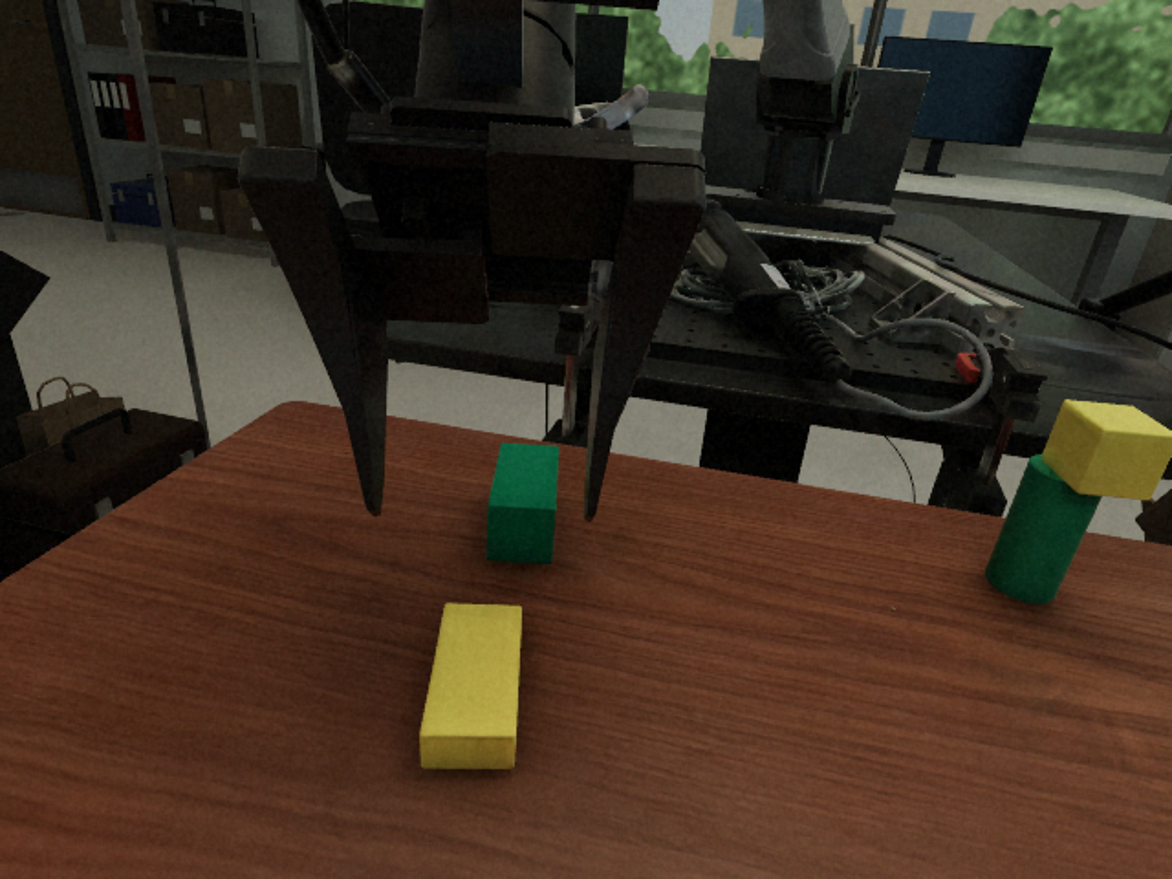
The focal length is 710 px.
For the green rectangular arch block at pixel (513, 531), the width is 2.9 cm.
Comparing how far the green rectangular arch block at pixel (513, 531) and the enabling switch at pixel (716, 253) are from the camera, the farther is the enabling switch.
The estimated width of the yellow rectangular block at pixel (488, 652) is 2.8 cm.
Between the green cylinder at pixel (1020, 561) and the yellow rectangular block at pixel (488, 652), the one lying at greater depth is the green cylinder.
